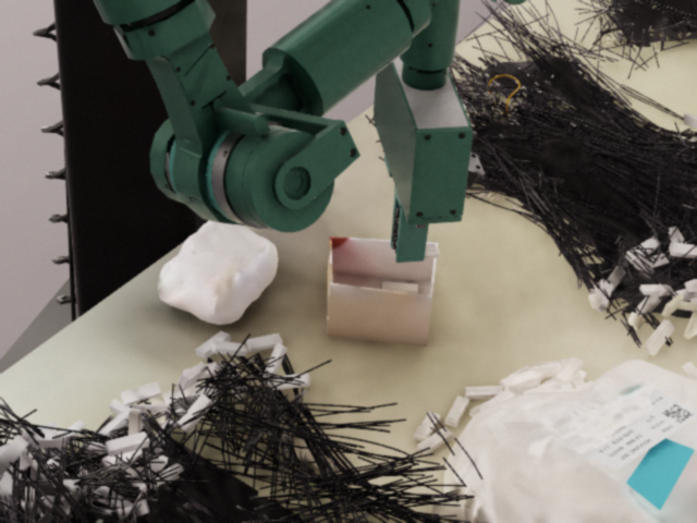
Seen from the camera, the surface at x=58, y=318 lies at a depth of 198 cm.
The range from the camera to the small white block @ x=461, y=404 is 136 cm.
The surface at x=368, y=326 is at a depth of 142 cm.
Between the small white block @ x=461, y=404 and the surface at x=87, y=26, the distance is 48 cm.
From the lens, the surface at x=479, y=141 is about 165 cm away.
